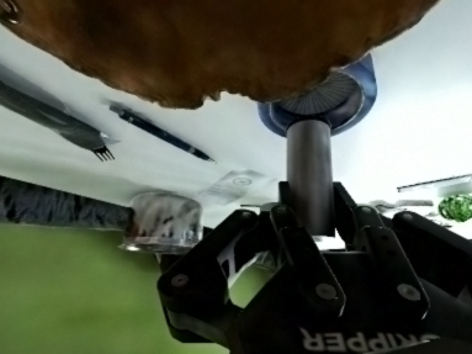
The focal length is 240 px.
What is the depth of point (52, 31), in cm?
12.8
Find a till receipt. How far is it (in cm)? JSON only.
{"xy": [226, 190], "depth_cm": 46.3}
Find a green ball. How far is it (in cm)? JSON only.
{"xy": [455, 211], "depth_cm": 45.8}
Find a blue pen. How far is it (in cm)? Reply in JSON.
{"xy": [166, 137], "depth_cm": 28.0}
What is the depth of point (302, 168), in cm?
15.2
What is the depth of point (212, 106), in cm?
24.4
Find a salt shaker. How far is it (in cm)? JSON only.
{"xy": [301, 163], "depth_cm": 15.3}
